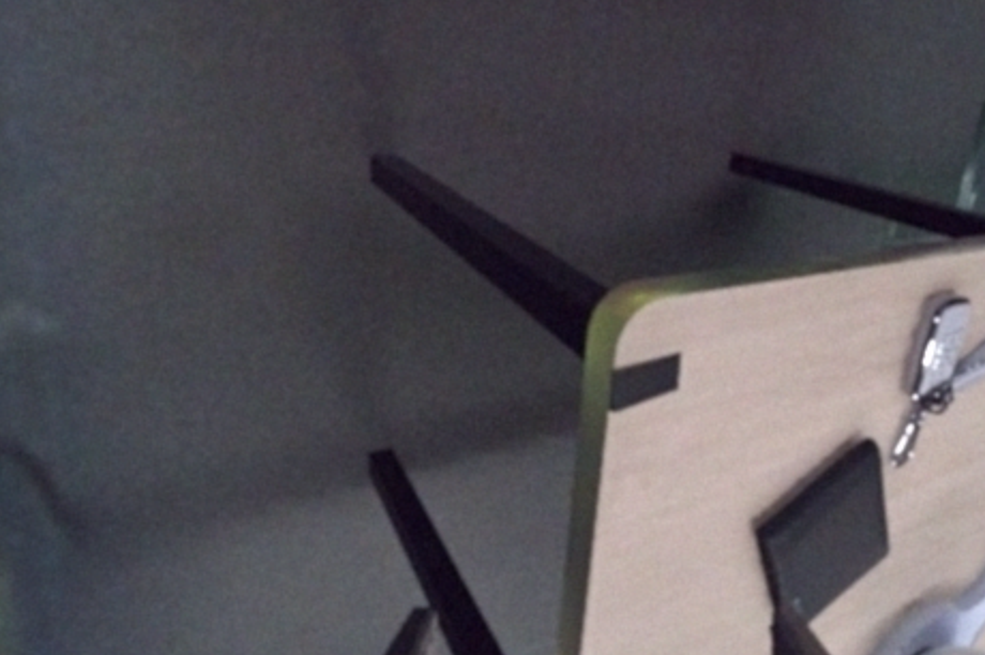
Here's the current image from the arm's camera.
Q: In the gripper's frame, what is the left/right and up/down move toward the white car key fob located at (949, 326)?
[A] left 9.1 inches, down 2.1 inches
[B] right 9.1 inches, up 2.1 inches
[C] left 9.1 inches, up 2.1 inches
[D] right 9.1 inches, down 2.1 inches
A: B
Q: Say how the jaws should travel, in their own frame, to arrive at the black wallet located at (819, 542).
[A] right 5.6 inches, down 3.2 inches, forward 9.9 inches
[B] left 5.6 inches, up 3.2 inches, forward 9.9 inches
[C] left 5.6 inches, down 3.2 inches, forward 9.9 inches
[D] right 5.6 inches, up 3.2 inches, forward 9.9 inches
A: A
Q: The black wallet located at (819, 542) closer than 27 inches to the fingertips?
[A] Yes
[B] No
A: A
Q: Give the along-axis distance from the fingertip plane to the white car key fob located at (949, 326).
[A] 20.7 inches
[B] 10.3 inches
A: B
